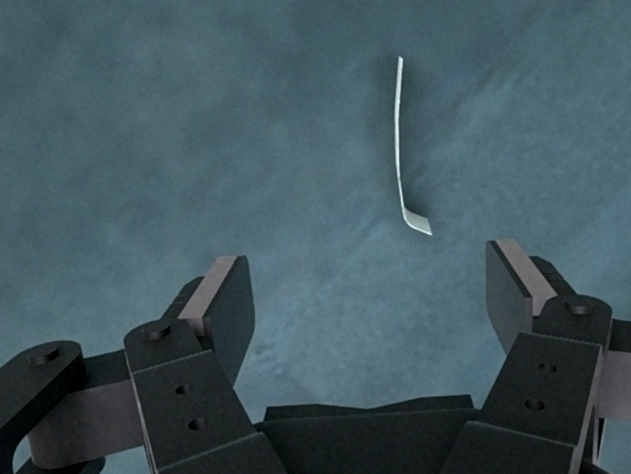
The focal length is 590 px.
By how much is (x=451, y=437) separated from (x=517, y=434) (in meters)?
0.01

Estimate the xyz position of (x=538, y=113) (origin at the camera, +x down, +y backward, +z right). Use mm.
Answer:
(-47, -216, 86)

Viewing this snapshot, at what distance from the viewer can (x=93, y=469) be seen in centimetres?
11.5

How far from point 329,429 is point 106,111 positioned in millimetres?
182

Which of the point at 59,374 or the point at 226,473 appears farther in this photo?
the point at 59,374

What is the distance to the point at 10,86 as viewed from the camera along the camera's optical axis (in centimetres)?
22.8

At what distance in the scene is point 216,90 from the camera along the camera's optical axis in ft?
0.73

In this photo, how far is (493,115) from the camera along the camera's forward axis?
218mm

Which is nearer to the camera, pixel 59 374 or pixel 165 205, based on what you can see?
pixel 59 374

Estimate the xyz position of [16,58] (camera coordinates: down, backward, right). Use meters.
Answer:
(-0.067, -0.224, -0.110)

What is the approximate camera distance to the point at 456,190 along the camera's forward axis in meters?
0.23

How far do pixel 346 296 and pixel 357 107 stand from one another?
7.9cm

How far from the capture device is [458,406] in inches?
3.41

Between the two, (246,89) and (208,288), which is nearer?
(208,288)

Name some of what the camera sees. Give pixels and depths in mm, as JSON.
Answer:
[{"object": "pale curved strip", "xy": [423, 223], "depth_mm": 225}]

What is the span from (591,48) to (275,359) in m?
0.18

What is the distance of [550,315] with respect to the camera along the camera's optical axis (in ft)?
0.34

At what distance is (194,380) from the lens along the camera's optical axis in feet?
0.29
